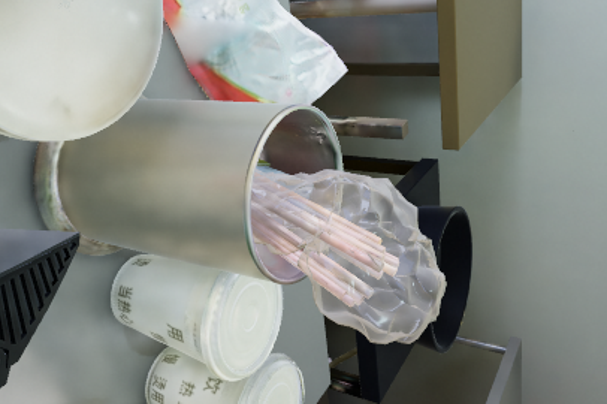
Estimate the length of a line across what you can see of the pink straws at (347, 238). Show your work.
True size: about 10.7 cm
Edges: (287, 175), (429, 323)
Size in pixels = sqrt((429 - 287)^2 + (323 - 175)^2) = 205 px
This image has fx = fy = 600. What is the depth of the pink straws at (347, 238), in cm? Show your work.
Depth = focal length * true size / size in pixels = 600 * 10.7 / 205 = 31.3 cm
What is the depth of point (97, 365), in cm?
42.2
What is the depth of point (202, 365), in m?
0.445
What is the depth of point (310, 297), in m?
0.685
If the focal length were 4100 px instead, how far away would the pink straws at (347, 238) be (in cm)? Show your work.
Depth = focal length * true size / size in pixels = 4100 * 10.7 / 205 = 214.0 cm
